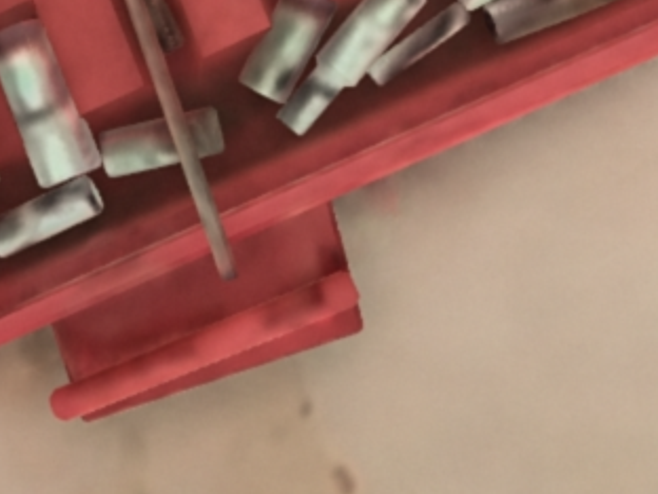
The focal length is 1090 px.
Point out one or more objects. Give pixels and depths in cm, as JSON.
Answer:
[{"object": "loose socket", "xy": [62, 201], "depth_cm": 18.5}]

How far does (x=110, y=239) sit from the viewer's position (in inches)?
7.22

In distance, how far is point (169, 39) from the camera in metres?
0.184

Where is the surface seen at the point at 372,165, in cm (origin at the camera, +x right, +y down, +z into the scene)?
(0.7, -1.3, 17.8)

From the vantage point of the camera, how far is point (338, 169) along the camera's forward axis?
0.582 feet

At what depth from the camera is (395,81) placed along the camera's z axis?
0.631 feet

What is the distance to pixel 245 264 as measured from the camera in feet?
0.593

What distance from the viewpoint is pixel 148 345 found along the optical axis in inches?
7.10

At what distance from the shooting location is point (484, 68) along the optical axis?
186 mm

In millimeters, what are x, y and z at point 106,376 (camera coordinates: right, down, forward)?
(-36, 21, 174)

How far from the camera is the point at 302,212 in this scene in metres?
0.179
